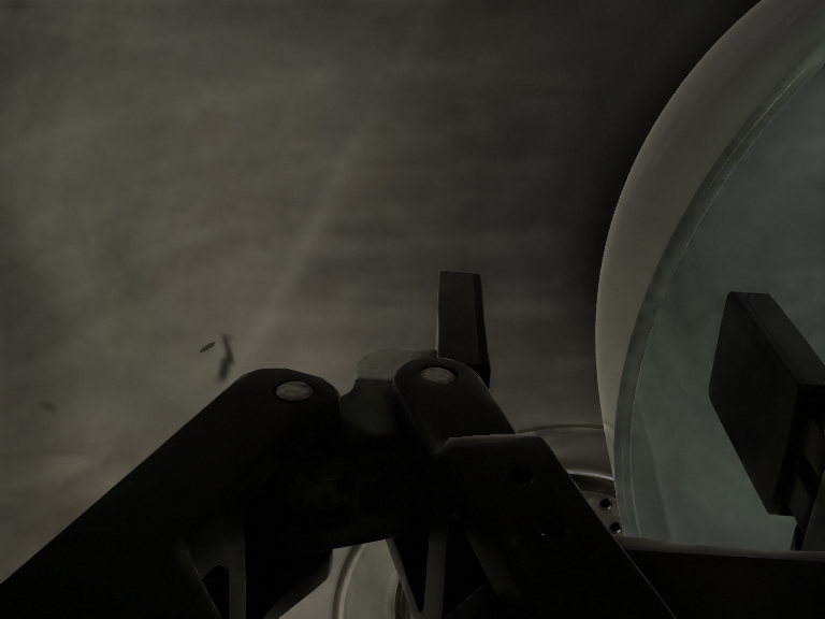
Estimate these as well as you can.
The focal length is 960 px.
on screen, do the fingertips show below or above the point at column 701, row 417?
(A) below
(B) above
(B) above
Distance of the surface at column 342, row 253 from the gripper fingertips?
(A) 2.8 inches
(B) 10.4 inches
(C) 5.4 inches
(A) 2.8 inches
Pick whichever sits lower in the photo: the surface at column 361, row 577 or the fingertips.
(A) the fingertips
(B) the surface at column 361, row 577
(B) the surface at column 361, row 577
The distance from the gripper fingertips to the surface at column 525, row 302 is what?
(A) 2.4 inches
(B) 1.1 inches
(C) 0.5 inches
(A) 2.4 inches
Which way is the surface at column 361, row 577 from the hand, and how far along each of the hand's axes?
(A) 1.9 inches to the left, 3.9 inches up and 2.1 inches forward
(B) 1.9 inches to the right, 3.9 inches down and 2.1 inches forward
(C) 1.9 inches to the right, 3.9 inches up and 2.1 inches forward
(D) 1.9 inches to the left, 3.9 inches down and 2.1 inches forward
(D) 1.9 inches to the left, 3.9 inches down and 2.1 inches forward
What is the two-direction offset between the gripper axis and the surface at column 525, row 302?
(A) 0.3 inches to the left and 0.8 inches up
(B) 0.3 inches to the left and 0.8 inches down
(B) 0.3 inches to the left and 0.8 inches down
